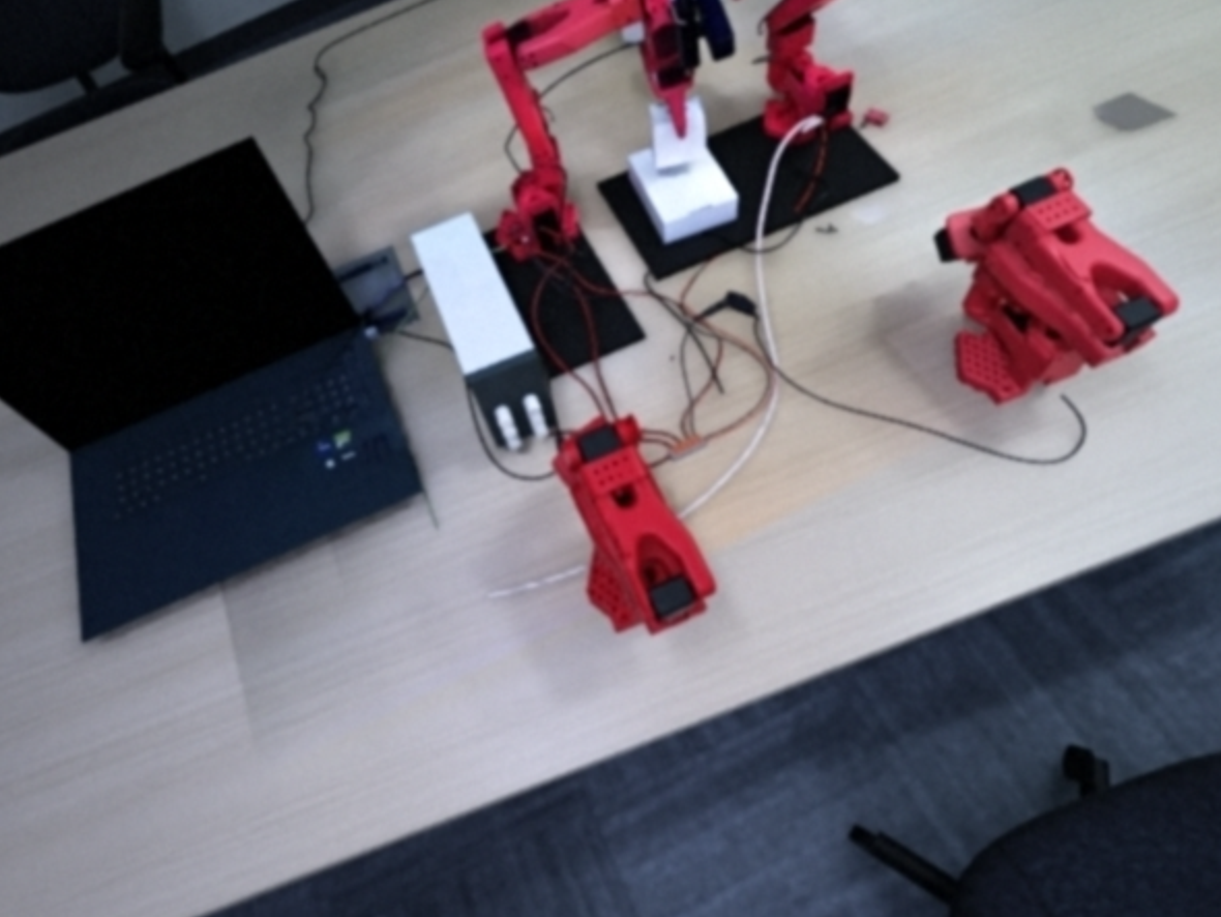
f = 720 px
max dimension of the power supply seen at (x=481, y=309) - 25.3cm.
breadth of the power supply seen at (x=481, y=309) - 7.0cm.
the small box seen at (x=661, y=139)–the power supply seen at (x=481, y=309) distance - 32.0cm.
